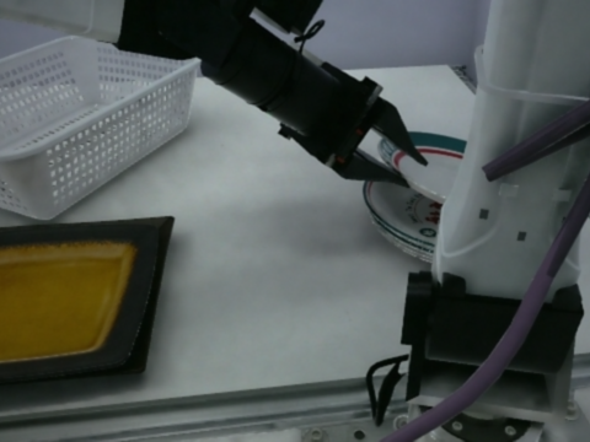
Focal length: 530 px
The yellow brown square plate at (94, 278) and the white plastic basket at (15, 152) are 14.5 centimetres apart.
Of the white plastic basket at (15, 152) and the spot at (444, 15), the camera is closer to the white plastic basket at (15, 152).
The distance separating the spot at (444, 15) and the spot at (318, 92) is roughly 65.7 centimetres.
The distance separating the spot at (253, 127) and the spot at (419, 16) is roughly 40.7 centimetres.
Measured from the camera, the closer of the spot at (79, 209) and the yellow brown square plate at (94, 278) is the yellow brown square plate at (94, 278).
